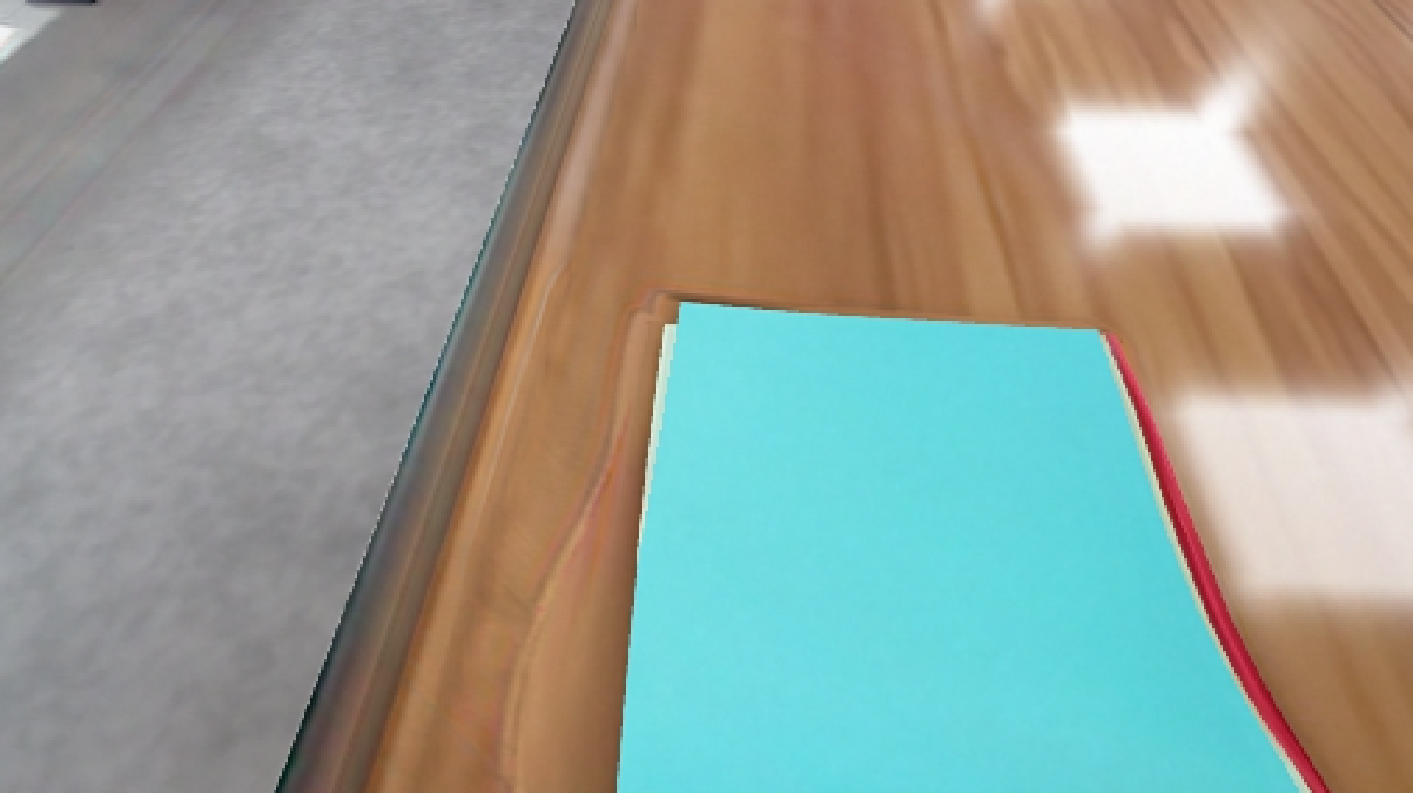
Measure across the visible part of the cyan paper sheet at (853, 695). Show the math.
Real span ≈ 21.6 cm
Edges: (625, 680), (1258, 723)
Apparent span = √((1258 − 625)² + (723 − 680)²) = 634 px
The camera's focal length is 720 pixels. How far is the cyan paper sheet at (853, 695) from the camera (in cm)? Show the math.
Distance from the camera = focal length × real span / apparent span = 720 × 21.6 / 634 = 24.5 cm
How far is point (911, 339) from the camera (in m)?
0.372
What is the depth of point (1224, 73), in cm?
50.4
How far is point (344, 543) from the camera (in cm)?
105.5
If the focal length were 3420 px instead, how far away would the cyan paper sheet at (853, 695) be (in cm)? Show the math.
Distance from the camera = focal length × real span / apparent span = 3420 × 21.6 / 634 = 116.5 cm
